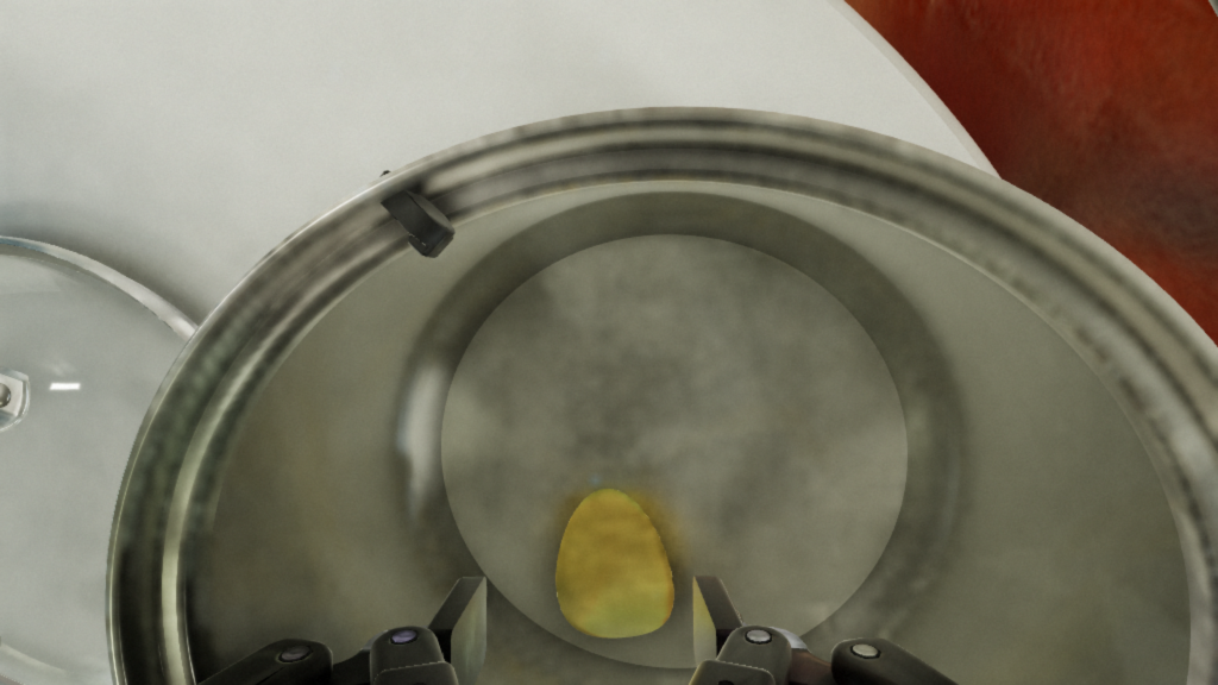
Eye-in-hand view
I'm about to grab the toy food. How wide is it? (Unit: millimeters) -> 33 millimeters or so.
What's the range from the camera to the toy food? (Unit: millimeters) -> Approximately 182 millimeters.
